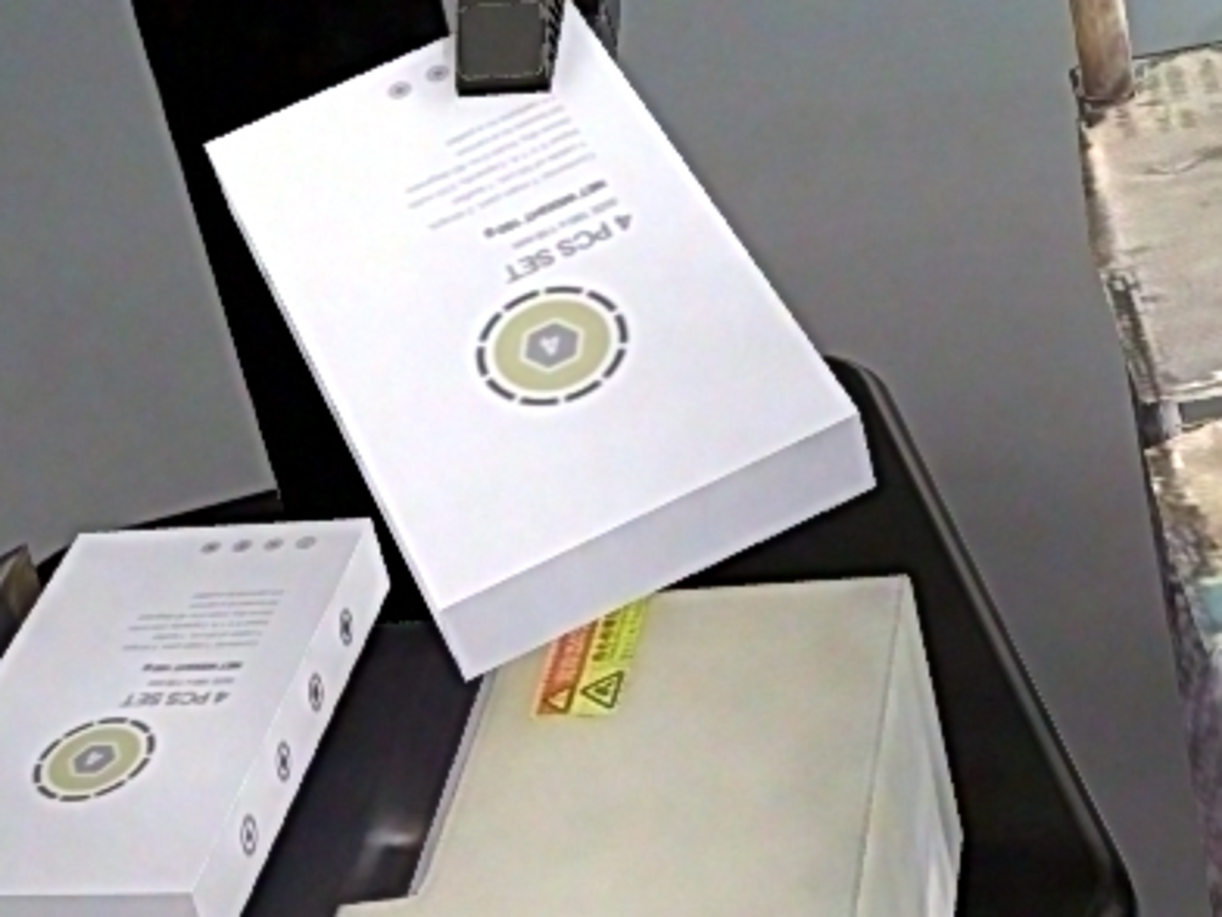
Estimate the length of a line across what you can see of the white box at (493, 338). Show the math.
True size ≈ 11.4 cm
Endpoints: (336, 417), (725, 223)
Apparent size = √((725 − 336)² + (417 − 223)²) = 435 px
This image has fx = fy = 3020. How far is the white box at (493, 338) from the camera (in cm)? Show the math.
Depth = focal length × true size / apparent size = 3020 × 11.4 / 435 = 79.1 cm
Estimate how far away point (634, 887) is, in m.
0.887
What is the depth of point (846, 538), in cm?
174.5
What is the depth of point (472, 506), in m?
0.742
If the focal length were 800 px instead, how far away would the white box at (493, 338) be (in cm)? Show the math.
Depth = focal length × true size / apparent size = 800 × 11.4 / 435 = 21.0 cm
